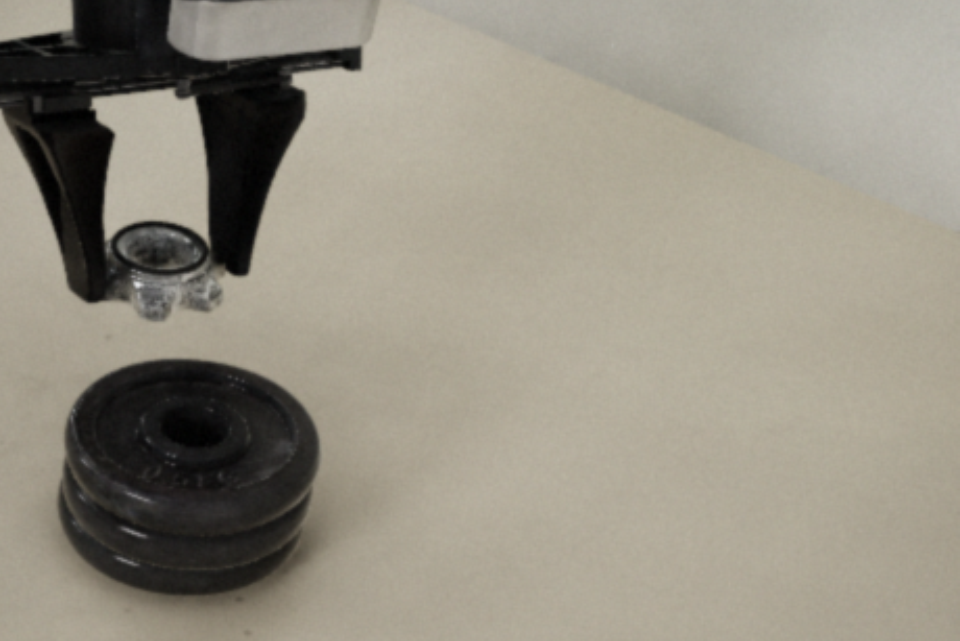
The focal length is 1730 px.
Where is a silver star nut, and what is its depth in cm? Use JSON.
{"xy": [155, 251], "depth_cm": 67.2}
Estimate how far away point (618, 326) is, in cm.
80.7
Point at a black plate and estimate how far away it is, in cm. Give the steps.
Location: (172, 404)
Opposite edges: (65, 447), (320, 447)
Apparent size = 320 - 65 = 255 px
Physical size ≈ 9.2 cm
Distance from the camera = focal length · physical size / apparent size = 1730 · 9.2 / 255 = 62.4 cm
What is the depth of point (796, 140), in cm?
96.3
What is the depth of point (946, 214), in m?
0.924
